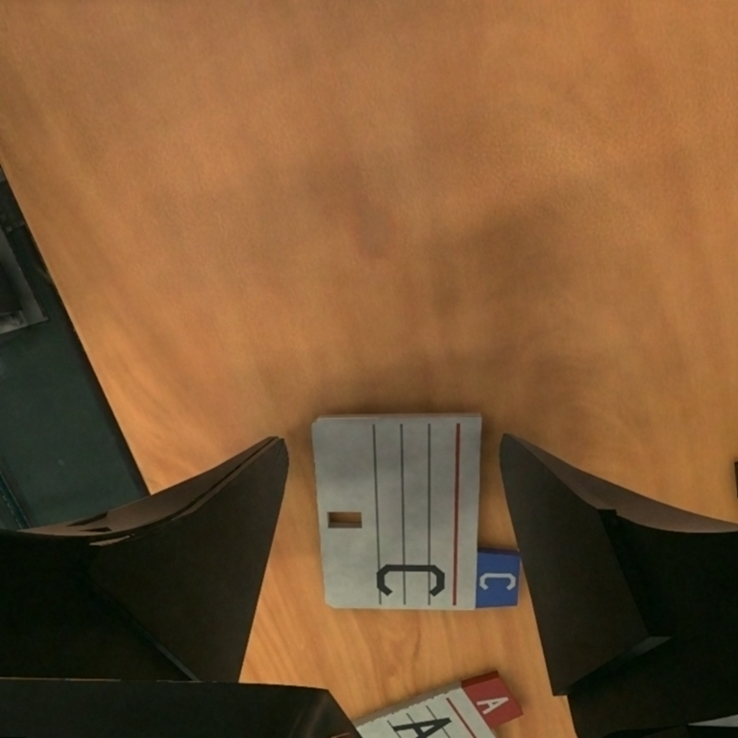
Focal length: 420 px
remaining TCP advance to pixel (28, 441) (inches): 0.5
hand lateral shift for pixel (28, 441) (inches; count right as positive): -5.8
pixel (71, 387) left-right relation to gripper: left
tool tip to pixel (257, 70) (inches): 4.8
